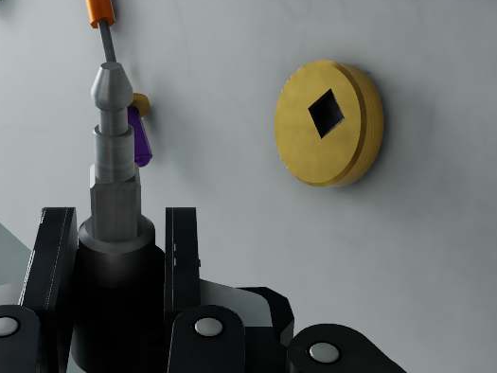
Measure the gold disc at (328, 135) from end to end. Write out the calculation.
True span ≈ 4.7 cm
Edges: (328, 60), (328, 186)
Span in pixels = 186 - 60 = 126 px
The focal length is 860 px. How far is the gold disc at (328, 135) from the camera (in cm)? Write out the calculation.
Distance from the camera = focal length * true span / span in pixels = 860 * 4.7 / 126 = 32.1 cm
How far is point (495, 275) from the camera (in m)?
0.276
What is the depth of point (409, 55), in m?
0.308
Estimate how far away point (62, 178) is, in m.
0.506
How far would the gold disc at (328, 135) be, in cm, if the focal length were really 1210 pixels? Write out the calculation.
Distance from the camera = focal length * true span / span in pixels = 1210 * 4.7 / 126 = 45.1 cm
